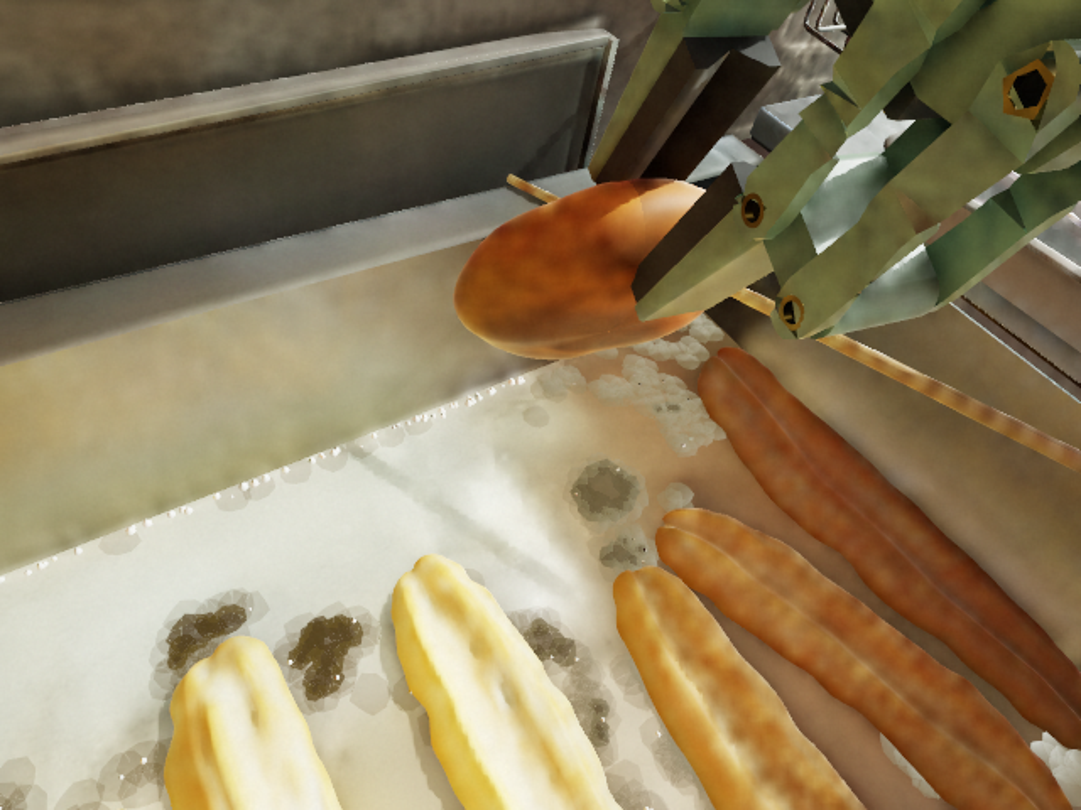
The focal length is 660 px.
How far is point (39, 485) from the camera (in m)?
0.329
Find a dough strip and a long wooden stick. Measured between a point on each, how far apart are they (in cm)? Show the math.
Dough strip: pixel (460, 685), depth ≈ 34.9 cm
Long wooden stick: pixel (946, 399), depth ≈ 34.7 cm
Difference in the image plane ≈ 29.6 cm
Depth difference = 34.9 - 34.7 = 0.2 cm
Distance = √(difference in the image plane² + depth difference²) = √(29.6² + 0.2²) = 29.6 cm
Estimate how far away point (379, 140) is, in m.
0.382
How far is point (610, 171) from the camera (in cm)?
16.9
